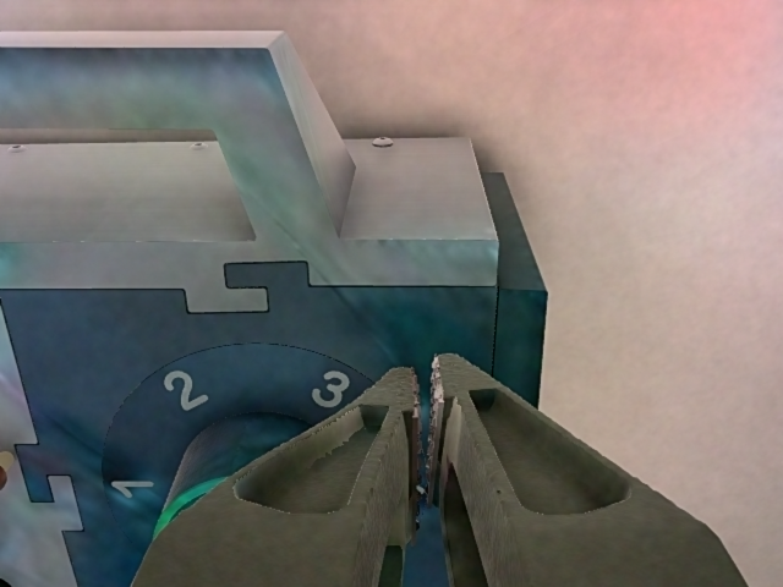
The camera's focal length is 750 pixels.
Tell me whether point [310, 423] sits left of the fingers. Return a boolean.
true

Looking down the gripper's axis, how far ahead of the tips is point [284, 247]?
3 centimetres

How far does the arm still need to advance before the fingertips are even with point [42, 522]?
3 centimetres

how far do the fingers have to go forward to get to point [310, 423]
3 centimetres

How far must the end effector travel sideways and vertically to aim directly at point [42, 522]?
9 centimetres left, 5 centimetres down

Does point [284, 247] lie left or right of the jaws?
left

